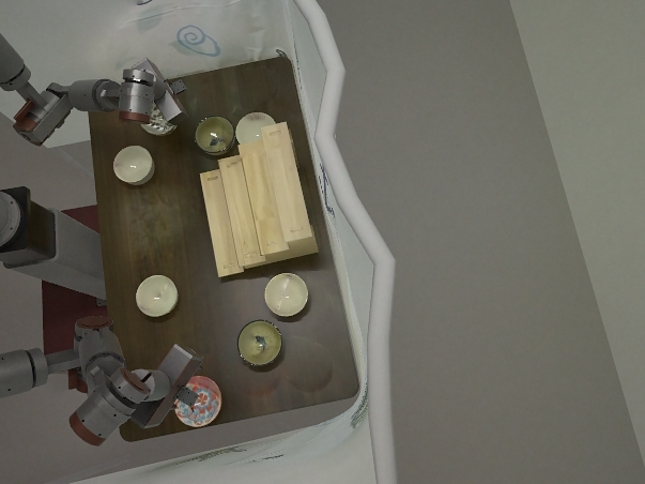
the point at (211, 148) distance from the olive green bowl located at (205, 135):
4 cm
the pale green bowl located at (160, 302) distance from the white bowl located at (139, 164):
40 cm
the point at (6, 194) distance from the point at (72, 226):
24 cm
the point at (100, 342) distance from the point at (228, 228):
53 cm
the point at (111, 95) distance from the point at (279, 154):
39 cm
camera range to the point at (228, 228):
143 cm
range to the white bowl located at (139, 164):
154 cm
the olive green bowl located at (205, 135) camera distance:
154 cm
